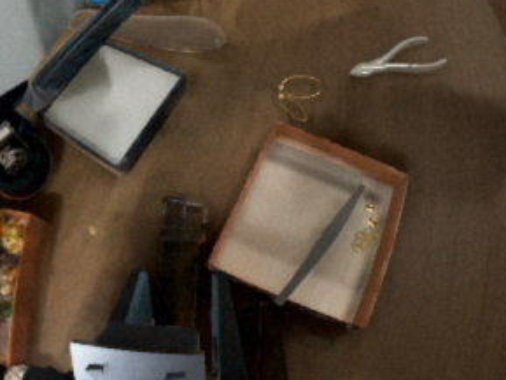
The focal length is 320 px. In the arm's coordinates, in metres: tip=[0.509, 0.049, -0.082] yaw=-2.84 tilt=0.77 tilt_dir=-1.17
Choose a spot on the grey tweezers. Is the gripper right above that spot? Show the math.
Grey tweezers: at (338, 221)
Going straight down, the gripper lands at: (184, 295)
Error right in the picture ~ 0.082 m
Error up in the picture ~ 0.035 m
Picture right, in the arm's axes = (cos(yaw), sin(yaw)) = (cos(-2.84), sin(-2.84)) = (-0.955, -0.297)
Picture up, in the arm's axes = (-sin(yaw), cos(yaw)) = (0.297, -0.955)
Move = error right * picture right + error up * picture up = 0.082 * (-0.955, -0.297) + 0.035 * (0.297, -0.955) = (-0.068, -0.058) m
Target = tip + move = (0.509, 0.049) + (-0.068, -0.058) = (0.441, -0.009) m
Length of the move = sqrt((-0.068)**2 + (-0.058)**2) = 0.089 m
Lined up (within 0.02 m)? 0.089 >= 0.02, so no
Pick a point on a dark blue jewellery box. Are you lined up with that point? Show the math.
Dark blue jewellery box: at (95, 77)
Going straight down, the gripper lands at: (184, 295)
Error right in the picture ~ -0.070 m
Error up in the picture ~ 0.144 m
Picture right, in the arm's axes = (cos(yaw), sin(yaw)) = (cos(-2.84), sin(-2.84)) = (-0.955, -0.297)
Picture up, in the arm's axes = (-sin(yaw), cos(yaw)) = (0.297, -0.955)
Move = error right * picture right + error up * picture up = -0.070 * (-0.955, -0.297) + 0.144 * (0.297, -0.955) = (0.110, -0.117) m
Target = tip + move = (0.509, 0.049) + (0.110, -0.117) = (0.619, -0.068) m
Length of the move = sqrt(0.110**2 + (-0.117)**2) = 0.161 m
Lined up (within 0.02 m)? 0.161 >= 0.02, so no
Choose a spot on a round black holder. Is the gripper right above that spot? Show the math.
Round black holder: at (9, 177)
Going straight down, the gripper lands at: (184, 295)
Error right in the picture ~ -0.120 m
Error up in the picture ~ 0.063 m
Picture right, in the arm's axes = (cos(yaw), sin(yaw)) = (cos(-2.84), sin(-2.84)) = (-0.955, -0.297)
Picture up, in the arm's axes = (-sin(yaw), cos(yaw)) = (0.297, -0.955)
Move = error right * picture right + error up * picture up = -0.120 * (-0.955, -0.297) + 0.063 * (0.297, -0.955) = (0.133, -0.025) m
Target = tip + move = (0.509, 0.049) + (0.133, -0.025) = (0.642, 0.024) m
Length of the move = sqrt(0.133**2 + (-0.025)**2) = 0.135 m
Lined up (within 0.02 m)? 0.135 >= 0.02, so no
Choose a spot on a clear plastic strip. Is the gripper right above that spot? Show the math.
Clear plastic strip: at (179, 41)
Going straight down, the gripper lands at: (184, 295)
Error right in the picture ~ -0.011 m
Error up in the picture ~ 0.184 m
Picture right, in the arm's axes = (cos(yaw), sin(yaw)) = (cos(-2.84), sin(-2.84)) = (-0.955, -0.297)
Picture up, in the arm's axes = (-sin(yaw), cos(yaw)) = (0.297, -0.955)
Move = error right * picture right + error up * picture up = -0.011 * (-0.955, -0.297) + 0.184 * (0.297, -0.955) = (0.065, -0.172) m
Target = tip + move = (0.509, 0.049) + (0.065, -0.172) = (0.574, -0.123) m
Length of the move = sqrt(0.065**2 + (-0.172)**2) = 0.184 m
Lined up (within 0.02 m)? 0.184 >= 0.02, so no
